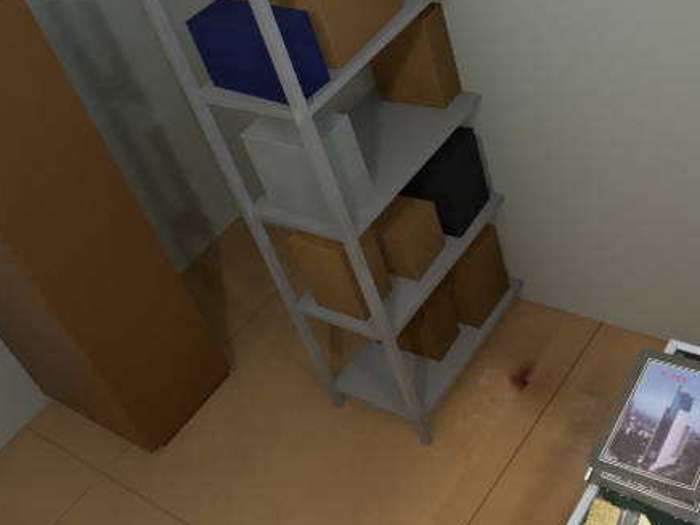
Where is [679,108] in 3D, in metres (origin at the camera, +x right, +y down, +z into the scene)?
(0.901, -0.421, 2.429)

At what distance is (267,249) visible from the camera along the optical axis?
111.21 inches

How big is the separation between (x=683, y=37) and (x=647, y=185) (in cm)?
54.0

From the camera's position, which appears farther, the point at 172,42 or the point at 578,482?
the point at 578,482

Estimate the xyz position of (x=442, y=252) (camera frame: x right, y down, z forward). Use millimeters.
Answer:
(306, -32, 2986)

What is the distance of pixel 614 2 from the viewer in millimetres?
2327

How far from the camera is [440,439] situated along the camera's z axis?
309.9 centimetres

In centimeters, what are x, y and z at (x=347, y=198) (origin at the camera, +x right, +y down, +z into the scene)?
(-0.6, -18.1, 253.5)

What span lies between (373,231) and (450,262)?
0.284 m

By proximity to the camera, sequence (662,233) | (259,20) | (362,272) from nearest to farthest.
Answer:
(259,20), (362,272), (662,233)

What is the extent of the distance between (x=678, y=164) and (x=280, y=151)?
3.741 ft

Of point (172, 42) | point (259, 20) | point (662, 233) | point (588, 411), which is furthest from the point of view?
point (588, 411)

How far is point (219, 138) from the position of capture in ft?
8.404

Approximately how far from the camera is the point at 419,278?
114.63 inches

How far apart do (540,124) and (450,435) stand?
1.098 meters

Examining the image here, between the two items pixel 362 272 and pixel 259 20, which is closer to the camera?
pixel 259 20

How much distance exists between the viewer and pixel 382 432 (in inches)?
125.64

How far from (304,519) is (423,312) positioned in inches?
31.13

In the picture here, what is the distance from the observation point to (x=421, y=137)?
2.763m

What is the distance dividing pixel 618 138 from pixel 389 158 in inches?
26.89

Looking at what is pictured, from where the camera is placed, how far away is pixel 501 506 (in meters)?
2.842

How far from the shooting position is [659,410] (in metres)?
1.658

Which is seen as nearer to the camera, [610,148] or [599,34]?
[599,34]
